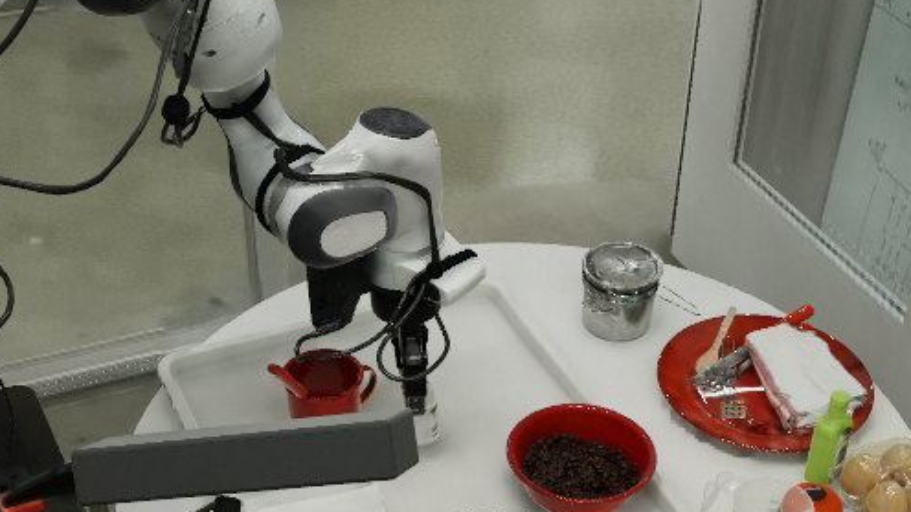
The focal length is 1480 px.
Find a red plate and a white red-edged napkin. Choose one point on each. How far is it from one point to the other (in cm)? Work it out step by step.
Red plate: pixel (687, 397), depth ≈ 174.5 cm
White red-edged napkin: pixel (796, 355), depth ≈ 177.8 cm
Offset across the image ≈ 14.3 cm
Depth offset = 177.8 − 174.5 = 3.3 cm
Straight-line distance = √(offset across the image² + depth offset²) = √(14.3² + 3.3²) = 14.7 cm
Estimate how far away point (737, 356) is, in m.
1.80
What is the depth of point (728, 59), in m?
2.91
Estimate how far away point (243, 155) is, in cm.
146.1
